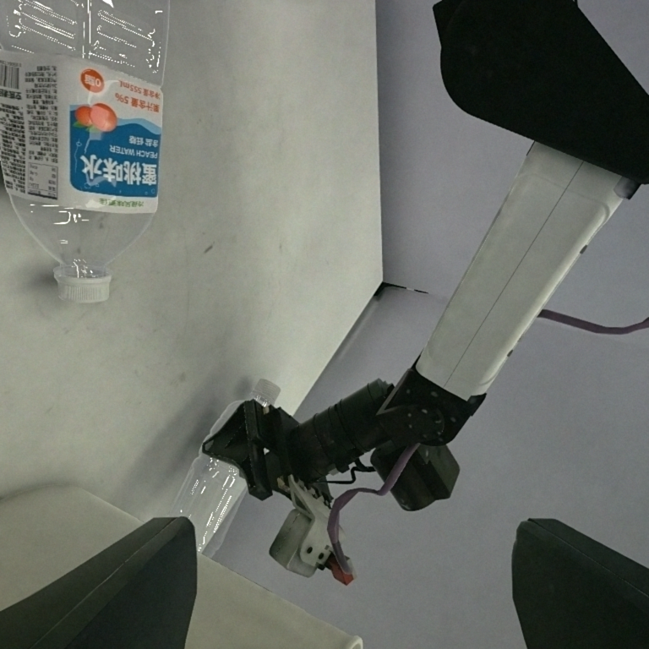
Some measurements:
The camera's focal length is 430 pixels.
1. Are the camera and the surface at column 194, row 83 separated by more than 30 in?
No
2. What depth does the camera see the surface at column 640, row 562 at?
20.4 in
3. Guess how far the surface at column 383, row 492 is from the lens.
15.6 in
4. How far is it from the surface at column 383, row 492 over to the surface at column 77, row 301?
11.7 in
